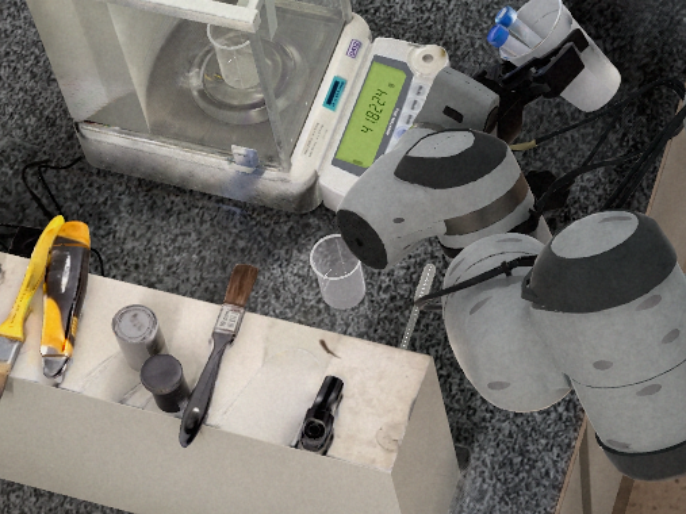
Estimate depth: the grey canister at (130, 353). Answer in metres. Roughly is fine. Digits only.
2.0
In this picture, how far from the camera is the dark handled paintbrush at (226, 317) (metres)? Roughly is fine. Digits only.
2.0
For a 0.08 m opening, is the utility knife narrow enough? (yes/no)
Yes.
